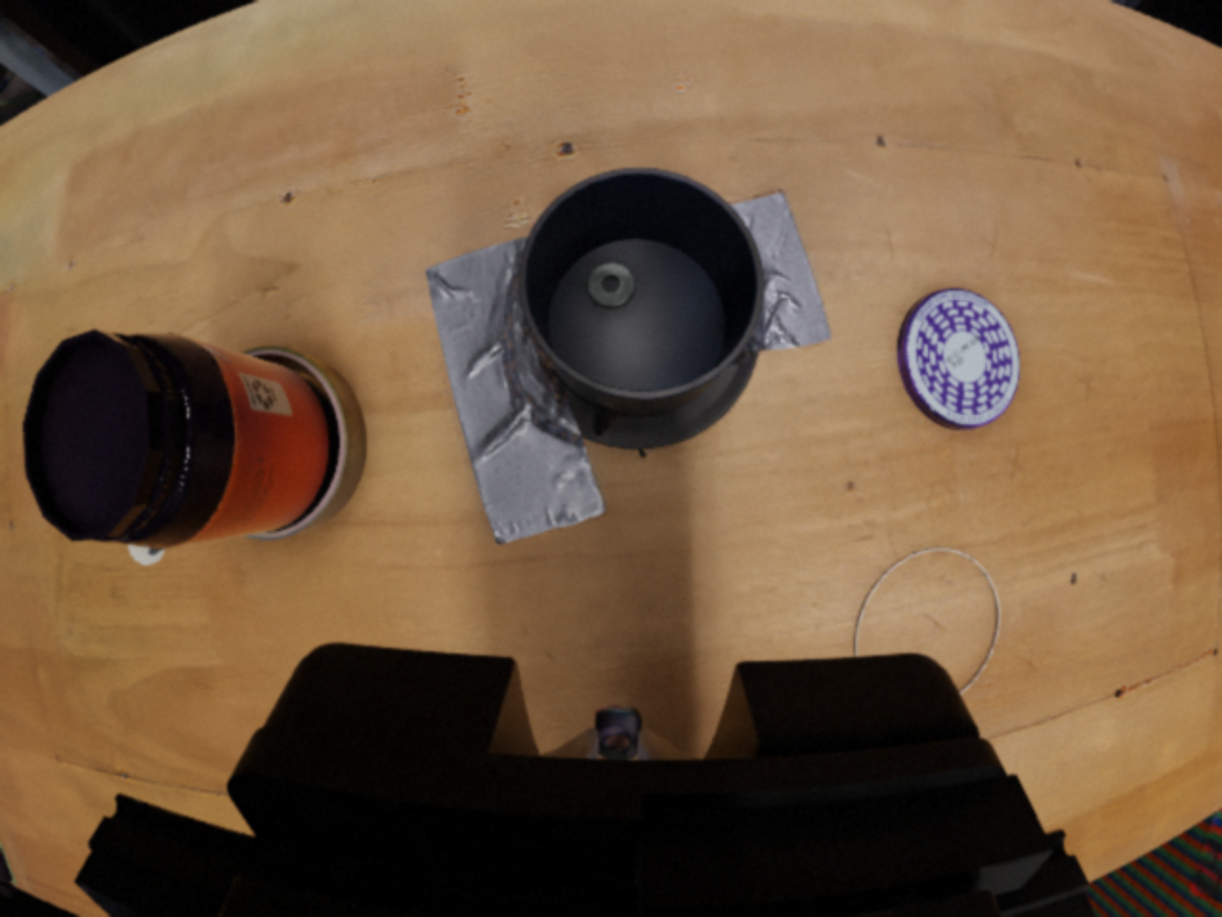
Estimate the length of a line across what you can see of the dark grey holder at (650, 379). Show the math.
Real span ≈ 7.8 cm
Edge pixels: (544, 354), (757, 249)
Apparent span = √((757 - 544)² + (354 - 249)²) = 237 px
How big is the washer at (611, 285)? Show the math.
Real span ≈ 2.0 cm
Edge pixels: (586, 285), (635, 285)
Apparent span = 635 - 586 = 49 px
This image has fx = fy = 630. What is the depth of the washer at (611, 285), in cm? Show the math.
Distance from the camera = focal length · real span / apparent span = 630 · 2.0 / 49 = 25.7 cm
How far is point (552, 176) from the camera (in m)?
0.264
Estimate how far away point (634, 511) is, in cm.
26.3
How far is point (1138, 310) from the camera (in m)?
0.264
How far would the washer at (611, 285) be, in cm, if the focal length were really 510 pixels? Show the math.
Distance from the camera = focal length · real span / apparent span = 510 · 2.0 / 49 = 20.8 cm
